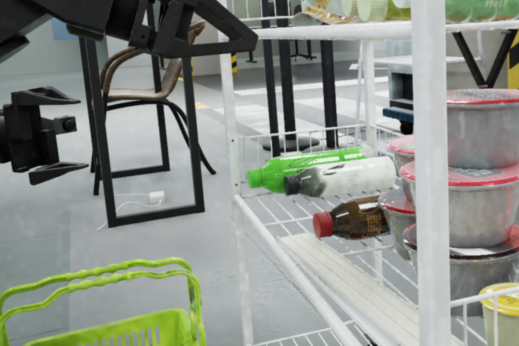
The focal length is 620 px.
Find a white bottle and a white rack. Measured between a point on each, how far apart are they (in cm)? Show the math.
White bottle: at (376, 176), depth ≈ 99.1 cm
White rack: at (430, 93), depth ≈ 34.9 cm
Gap in the image plane ≈ 9.4 cm
Depth gap = 99.1 − 34.9 = 64.2 cm
Total distance = √(gap in the image plane² + depth gap²) = √(9.4² + 64.2²) = 64.9 cm
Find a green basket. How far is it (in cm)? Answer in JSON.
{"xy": [184, 329], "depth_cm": 97.8}
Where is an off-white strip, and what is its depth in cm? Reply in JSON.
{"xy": [341, 270], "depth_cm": 67.4}
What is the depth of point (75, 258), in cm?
184.7
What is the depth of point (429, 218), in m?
0.36
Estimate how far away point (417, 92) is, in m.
0.35
